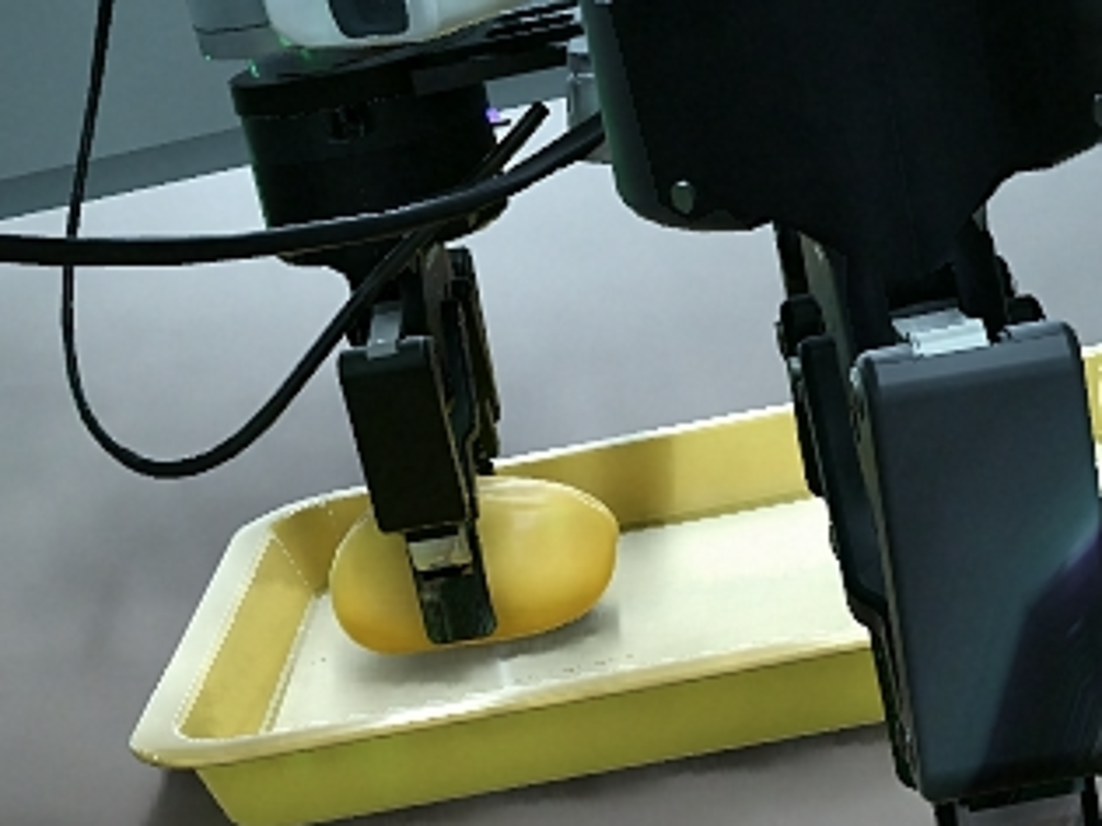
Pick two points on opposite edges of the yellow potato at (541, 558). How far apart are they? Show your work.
Physical size ~ 4.7 cm
Opposite edges: (534, 633), (550, 483)
Size in the image = sqrt((550 - 534)**2 + (633 - 483)**2) = 151 px
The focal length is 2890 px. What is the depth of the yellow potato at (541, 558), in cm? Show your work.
Distance = focal length * physical size / size in the image = 2890 * 4.7 / 151 = 90.0 cm
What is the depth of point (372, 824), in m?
0.816
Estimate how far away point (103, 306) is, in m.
1.682
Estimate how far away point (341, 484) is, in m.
1.179
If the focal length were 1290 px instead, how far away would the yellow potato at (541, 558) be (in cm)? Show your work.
Distance = focal length * physical size / size in the image = 1290 * 4.7 / 151 = 40.2 cm
